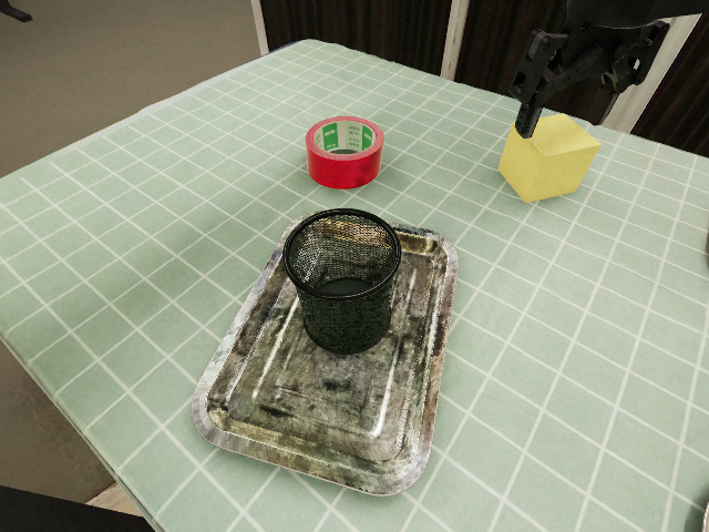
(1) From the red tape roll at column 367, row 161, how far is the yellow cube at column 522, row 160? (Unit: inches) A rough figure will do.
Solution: Measured in 3D, the distance from the red tape roll at column 367, row 161 to the yellow cube at column 522, row 160 is 7 inches.
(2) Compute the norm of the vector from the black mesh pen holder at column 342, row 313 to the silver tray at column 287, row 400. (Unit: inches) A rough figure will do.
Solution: A string stretched from the black mesh pen holder at column 342, row 313 to the silver tray at column 287, row 400 would measure 4 inches.
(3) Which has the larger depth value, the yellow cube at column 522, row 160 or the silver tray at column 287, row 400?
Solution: Comparing how far the yellow cube at column 522, row 160 and the silver tray at column 287, row 400 are from the camera, the farther is the yellow cube.
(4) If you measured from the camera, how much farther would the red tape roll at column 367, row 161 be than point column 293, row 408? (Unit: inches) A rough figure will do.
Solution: The depth gap between point column 293, row 408 and the farther red tape roll at column 367, row 161 is 6 inches.
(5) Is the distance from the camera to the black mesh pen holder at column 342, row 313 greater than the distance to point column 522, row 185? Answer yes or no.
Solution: No.
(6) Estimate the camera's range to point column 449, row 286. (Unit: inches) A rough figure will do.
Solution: The z-distance from the camera to point column 449, row 286 is 14 inches.
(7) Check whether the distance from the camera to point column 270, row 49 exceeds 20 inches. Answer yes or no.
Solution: Yes.
